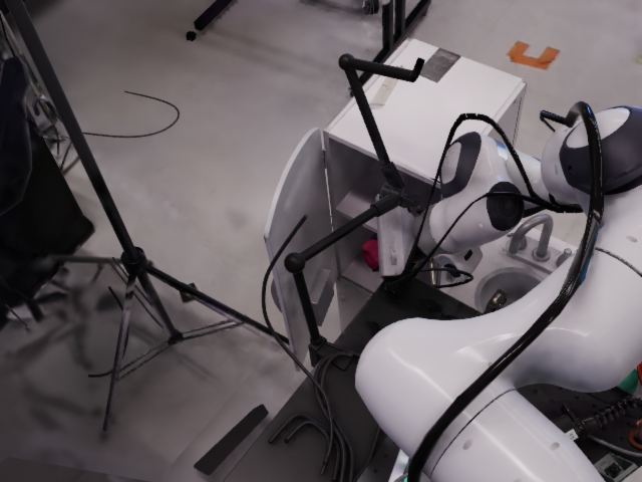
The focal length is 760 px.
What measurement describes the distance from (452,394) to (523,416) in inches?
2.34

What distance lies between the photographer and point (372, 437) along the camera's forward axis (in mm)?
1080

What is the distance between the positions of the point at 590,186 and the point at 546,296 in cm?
14.9

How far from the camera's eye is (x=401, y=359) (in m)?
0.664

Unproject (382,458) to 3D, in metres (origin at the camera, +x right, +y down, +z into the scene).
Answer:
(0.085, 0.301, 1.050)

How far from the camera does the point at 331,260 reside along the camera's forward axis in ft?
5.364

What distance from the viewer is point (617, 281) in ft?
2.156

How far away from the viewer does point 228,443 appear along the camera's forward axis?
179.6 centimetres

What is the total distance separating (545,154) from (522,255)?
66.0 centimetres

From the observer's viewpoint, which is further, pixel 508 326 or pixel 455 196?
pixel 455 196

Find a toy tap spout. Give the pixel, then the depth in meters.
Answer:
(526, 229), 1.470 meters

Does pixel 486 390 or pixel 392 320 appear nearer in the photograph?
pixel 486 390

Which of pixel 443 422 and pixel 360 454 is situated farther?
pixel 360 454

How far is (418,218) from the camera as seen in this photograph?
121.1cm

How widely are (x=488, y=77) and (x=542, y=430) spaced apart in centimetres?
91.9

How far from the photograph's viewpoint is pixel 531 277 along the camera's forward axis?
159.2 centimetres

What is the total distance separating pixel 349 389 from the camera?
1128mm

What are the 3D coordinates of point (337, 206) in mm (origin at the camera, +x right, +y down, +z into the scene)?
(33, -70, 1527)
